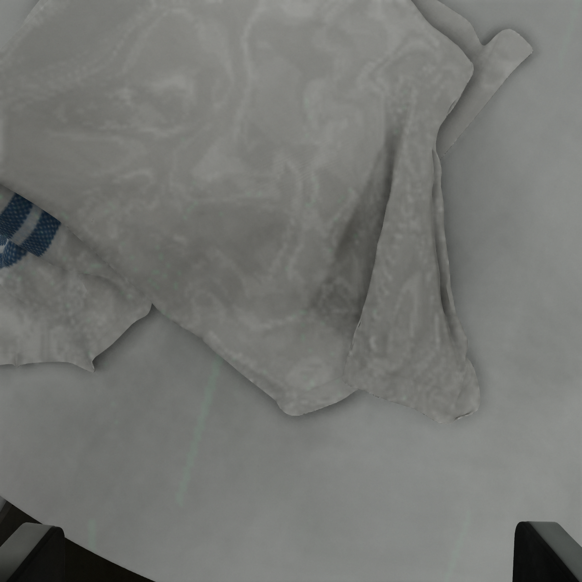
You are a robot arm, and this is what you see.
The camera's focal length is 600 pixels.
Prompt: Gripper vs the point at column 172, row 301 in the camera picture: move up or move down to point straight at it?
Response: up

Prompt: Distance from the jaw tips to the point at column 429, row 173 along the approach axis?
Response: 4.6 inches

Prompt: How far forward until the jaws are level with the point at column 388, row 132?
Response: 5.4 inches

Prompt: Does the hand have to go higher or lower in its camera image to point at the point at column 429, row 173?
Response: up

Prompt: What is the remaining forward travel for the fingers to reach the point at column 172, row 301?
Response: 6.0 inches

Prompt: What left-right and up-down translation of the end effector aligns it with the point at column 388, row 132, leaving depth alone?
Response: 1.6 inches to the right and 4.2 inches up

